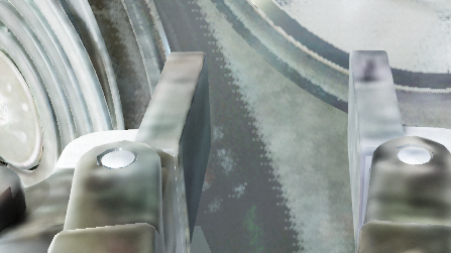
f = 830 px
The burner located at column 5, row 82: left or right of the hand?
Left, that's it.
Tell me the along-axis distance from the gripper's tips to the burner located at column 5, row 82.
5.7 inches along the approach axis.
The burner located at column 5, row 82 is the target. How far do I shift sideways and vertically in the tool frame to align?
Move the gripper 4.4 inches to the left and 2.7 inches down.
